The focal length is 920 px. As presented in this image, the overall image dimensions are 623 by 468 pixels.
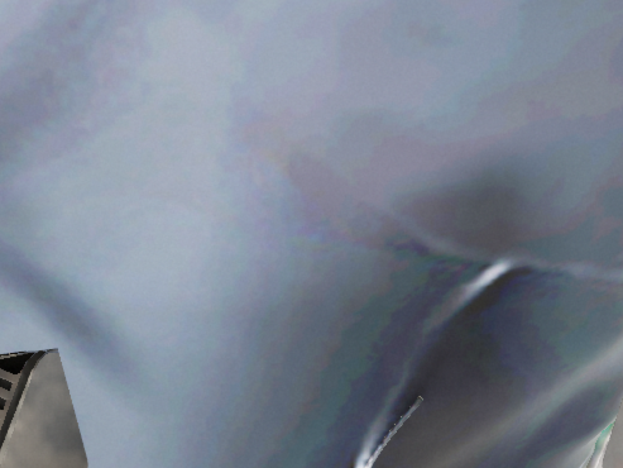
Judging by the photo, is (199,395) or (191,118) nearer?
(191,118)

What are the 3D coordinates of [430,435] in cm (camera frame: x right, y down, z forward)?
(2.5, 4.3, 19.7)

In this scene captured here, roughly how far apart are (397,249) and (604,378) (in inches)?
3.11

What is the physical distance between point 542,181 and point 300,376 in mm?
59

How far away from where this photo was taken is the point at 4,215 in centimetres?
15.7

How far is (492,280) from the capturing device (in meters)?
0.178

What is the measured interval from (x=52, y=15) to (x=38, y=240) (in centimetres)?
3.9

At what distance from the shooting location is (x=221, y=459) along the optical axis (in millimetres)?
187

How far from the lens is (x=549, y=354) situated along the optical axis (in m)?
0.191

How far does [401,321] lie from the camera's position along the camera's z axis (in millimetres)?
177

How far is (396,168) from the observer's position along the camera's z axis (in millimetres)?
159

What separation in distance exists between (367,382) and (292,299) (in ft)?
0.087

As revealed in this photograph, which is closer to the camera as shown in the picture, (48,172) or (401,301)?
(48,172)

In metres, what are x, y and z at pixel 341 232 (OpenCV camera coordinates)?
(0.005, 0.000, 0.163)

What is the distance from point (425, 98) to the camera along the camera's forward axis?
0.506ft

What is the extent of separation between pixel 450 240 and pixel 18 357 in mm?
88

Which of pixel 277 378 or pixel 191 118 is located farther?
pixel 277 378

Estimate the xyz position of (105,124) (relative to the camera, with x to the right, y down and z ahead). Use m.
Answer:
(-0.033, -0.018, 0.149)

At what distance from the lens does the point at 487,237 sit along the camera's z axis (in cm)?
17.2

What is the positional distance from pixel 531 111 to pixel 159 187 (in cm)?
6.5

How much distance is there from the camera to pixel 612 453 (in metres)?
0.122
